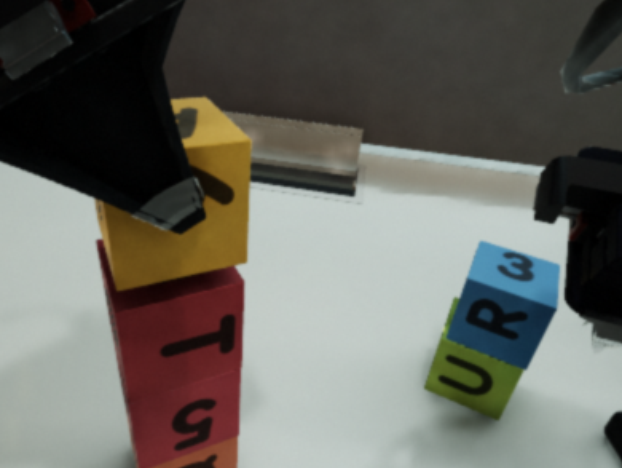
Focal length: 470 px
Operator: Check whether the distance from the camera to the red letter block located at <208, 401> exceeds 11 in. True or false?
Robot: false
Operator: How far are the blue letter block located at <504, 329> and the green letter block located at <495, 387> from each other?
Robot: 1.8 in
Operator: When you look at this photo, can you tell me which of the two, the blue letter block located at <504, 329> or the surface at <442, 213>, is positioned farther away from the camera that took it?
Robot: the surface at <442, 213>
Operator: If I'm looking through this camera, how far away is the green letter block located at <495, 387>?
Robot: 12.5 in
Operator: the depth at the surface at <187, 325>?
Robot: 7.2 in
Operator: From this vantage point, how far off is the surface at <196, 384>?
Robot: 8.0 in
